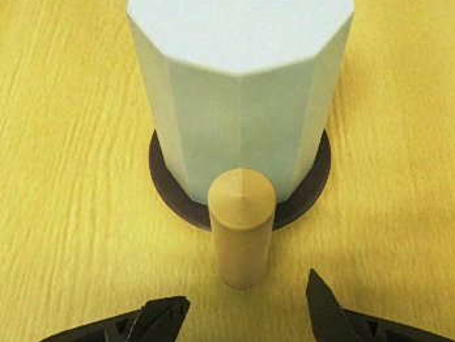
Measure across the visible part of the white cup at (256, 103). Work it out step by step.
True span ≈ 7.9 cm
Edges: (141, 75), (325, 121)
Span in the image = √((325 - 141)² + (121 - 75)²) = 190 px
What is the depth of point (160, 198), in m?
0.241
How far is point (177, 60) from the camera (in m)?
0.144
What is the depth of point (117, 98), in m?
0.271
